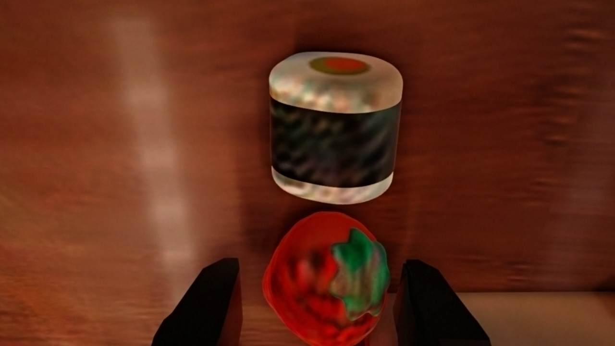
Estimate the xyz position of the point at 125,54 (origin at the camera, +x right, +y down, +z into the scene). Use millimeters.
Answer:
(-54, -36, 133)

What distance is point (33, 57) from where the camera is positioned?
13.3 centimetres

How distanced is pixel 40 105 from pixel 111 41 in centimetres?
3.3

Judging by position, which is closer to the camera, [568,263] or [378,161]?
[378,161]

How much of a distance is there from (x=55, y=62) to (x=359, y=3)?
0.301 feet

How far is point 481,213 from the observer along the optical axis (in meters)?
0.162

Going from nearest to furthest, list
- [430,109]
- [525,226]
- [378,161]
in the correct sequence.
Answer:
[378,161] → [430,109] → [525,226]

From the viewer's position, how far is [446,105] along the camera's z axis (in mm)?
141

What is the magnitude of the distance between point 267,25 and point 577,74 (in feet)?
0.314

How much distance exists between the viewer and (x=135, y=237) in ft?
0.544

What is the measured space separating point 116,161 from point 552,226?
0.158 meters

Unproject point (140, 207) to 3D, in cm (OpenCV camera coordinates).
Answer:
(-6.0, 1.3, 15.9)

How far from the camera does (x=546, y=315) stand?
170 mm

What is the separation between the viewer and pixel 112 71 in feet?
0.443

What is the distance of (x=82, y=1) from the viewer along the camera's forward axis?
12.5cm

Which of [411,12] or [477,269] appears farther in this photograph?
[477,269]

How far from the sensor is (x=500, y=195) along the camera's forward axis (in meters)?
0.158
